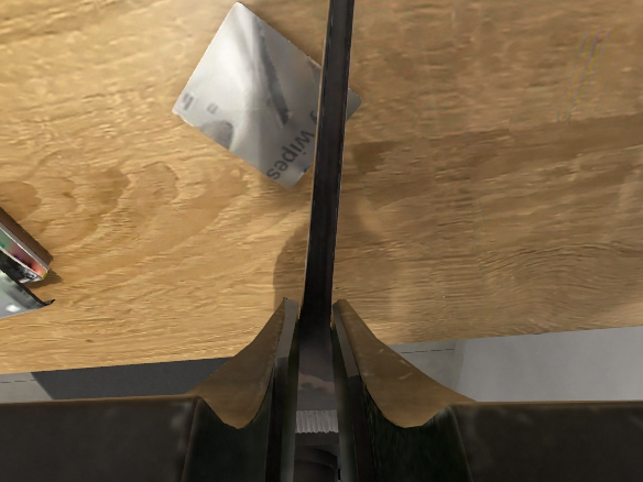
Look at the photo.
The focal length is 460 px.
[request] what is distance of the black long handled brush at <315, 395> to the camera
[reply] 171 mm
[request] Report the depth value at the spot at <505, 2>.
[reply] 143 mm
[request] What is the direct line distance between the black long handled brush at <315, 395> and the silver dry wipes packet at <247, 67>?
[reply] 118 mm
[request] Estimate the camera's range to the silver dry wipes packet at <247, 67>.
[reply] 153 mm
